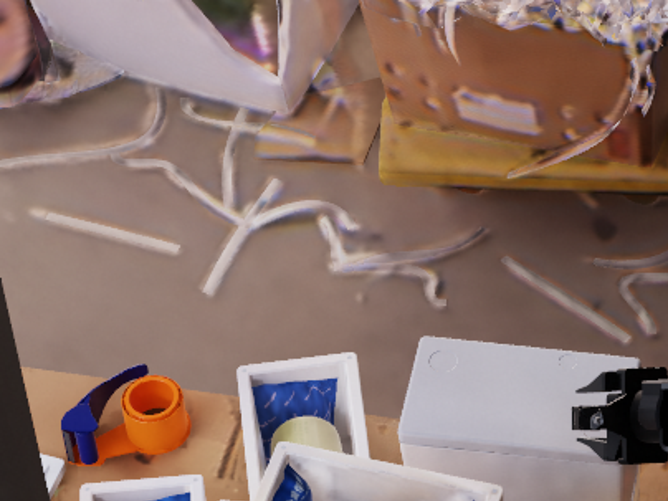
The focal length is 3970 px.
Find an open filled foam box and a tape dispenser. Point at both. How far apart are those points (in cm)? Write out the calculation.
Open filled foam box: at (260, 374), depth ≈ 477.7 cm
Tape dispenser: at (147, 391), depth ≈ 491.6 cm
Offset in the image plane ≈ 15.0 cm
Depth offset = 491.6 - 477.7 = 13.9 cm
Distance = sqrt(offset in the image plane^2 + depth offset^2) = sqrt(15.0^2 + 13.9^2) = 20.5 cm
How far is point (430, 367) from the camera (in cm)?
452.2
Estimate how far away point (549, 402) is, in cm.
448.1
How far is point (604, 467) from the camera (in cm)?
444.8
